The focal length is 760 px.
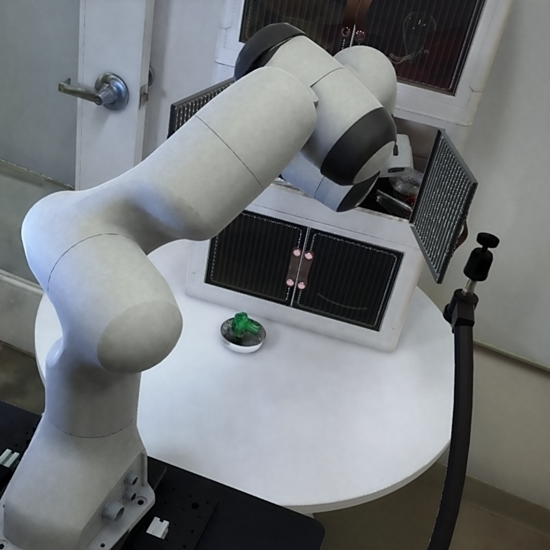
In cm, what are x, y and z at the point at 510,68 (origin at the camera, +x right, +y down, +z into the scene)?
(50.2, -44.0, 161.8)

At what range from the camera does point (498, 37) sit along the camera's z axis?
1240mm

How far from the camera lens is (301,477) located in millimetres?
1318

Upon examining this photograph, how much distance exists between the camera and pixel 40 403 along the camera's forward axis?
2.302 meters

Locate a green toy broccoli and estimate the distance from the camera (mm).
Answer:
[241,325], 1558 mm

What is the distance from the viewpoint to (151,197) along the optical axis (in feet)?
2.549

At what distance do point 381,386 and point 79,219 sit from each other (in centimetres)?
90.3

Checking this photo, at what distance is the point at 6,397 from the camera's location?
7.542ft

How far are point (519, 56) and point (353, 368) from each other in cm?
74.4

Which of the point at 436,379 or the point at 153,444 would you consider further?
the point at 436,379

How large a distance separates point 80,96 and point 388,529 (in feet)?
4.691

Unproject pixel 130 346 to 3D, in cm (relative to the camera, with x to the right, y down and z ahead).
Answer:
(-13.8, 6.8, 72.4)

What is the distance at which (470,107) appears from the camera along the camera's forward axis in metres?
1.308

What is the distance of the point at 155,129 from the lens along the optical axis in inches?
79.71

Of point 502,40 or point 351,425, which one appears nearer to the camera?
point 351,425

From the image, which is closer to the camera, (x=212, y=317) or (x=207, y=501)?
(x=207, y=501)

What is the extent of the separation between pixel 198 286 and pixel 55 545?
0.830m

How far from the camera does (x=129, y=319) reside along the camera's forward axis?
2.354ft
